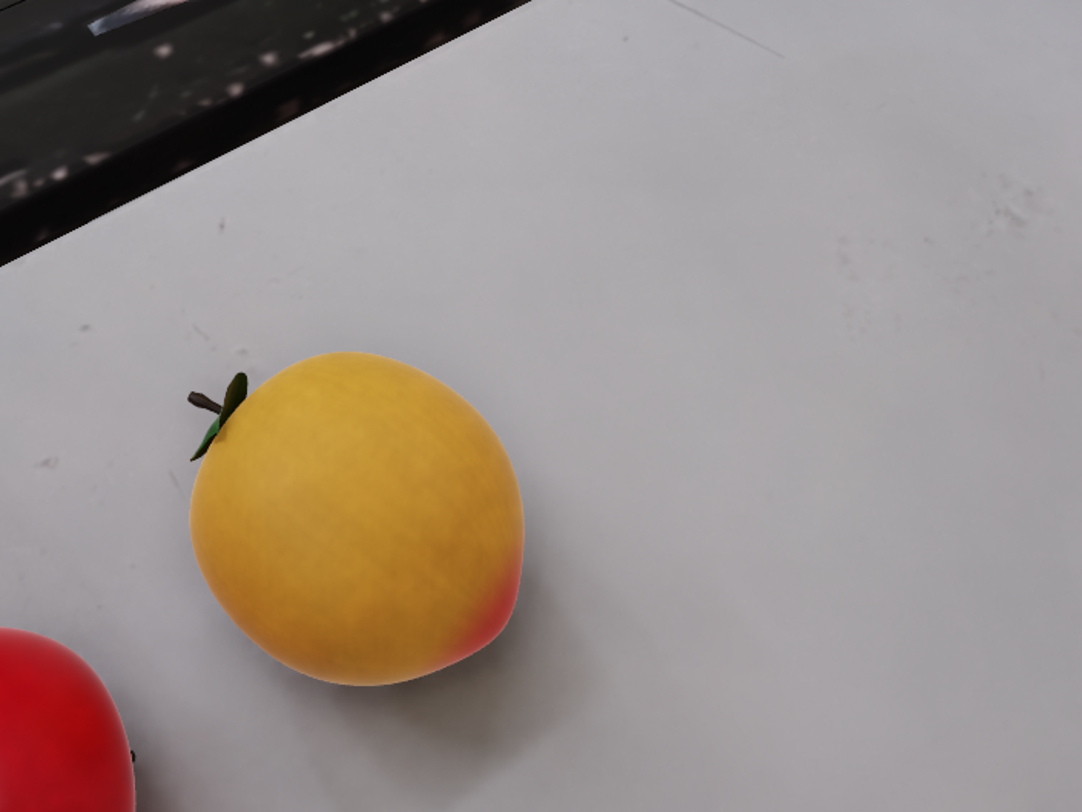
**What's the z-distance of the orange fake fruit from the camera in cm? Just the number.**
16.9

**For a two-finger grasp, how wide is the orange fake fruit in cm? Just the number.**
7.3

